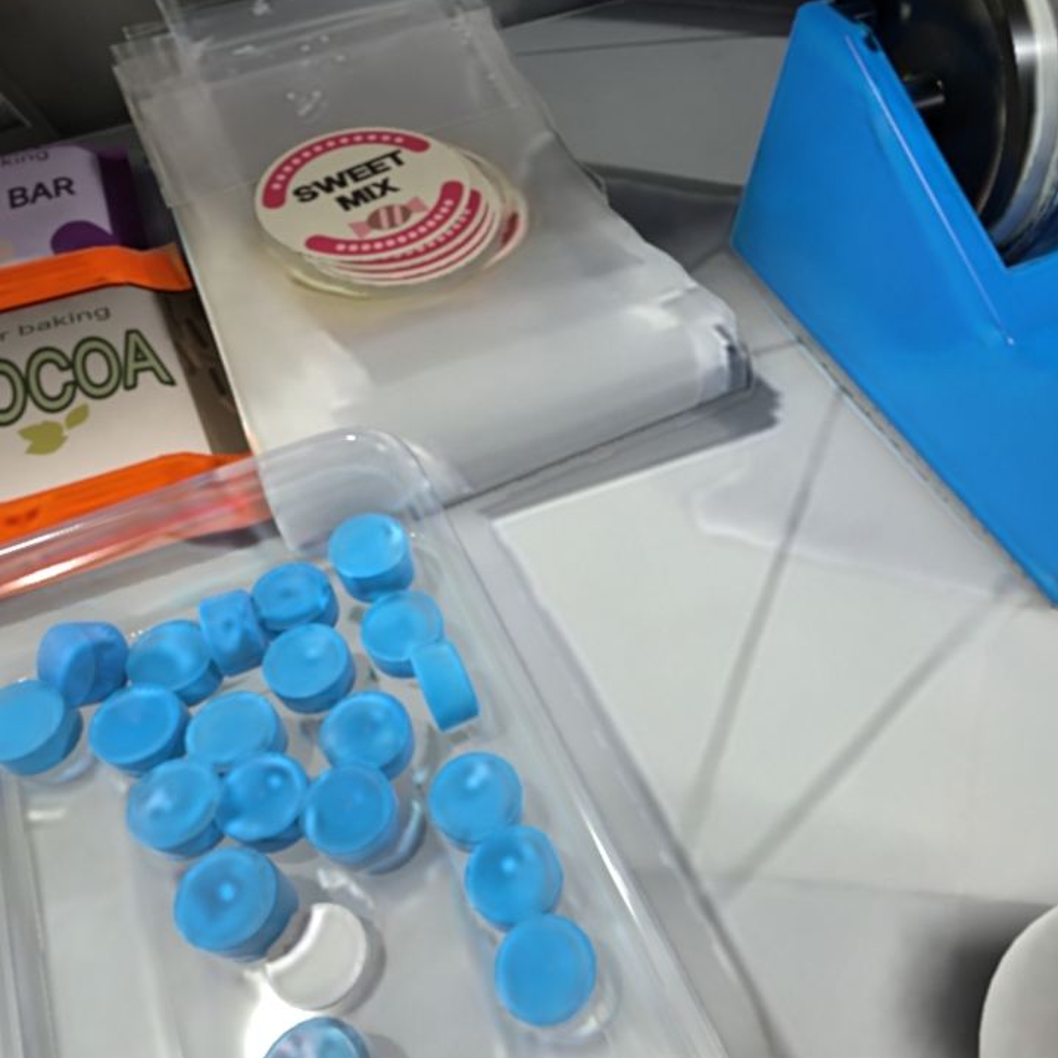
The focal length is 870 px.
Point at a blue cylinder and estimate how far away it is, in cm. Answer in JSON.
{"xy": [558, 989], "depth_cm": 15.6}
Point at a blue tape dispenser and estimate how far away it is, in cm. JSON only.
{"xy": [849, 217], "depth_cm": 23.6}
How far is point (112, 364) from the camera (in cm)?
24.0
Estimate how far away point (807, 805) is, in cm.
18.7
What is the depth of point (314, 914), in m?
0.168
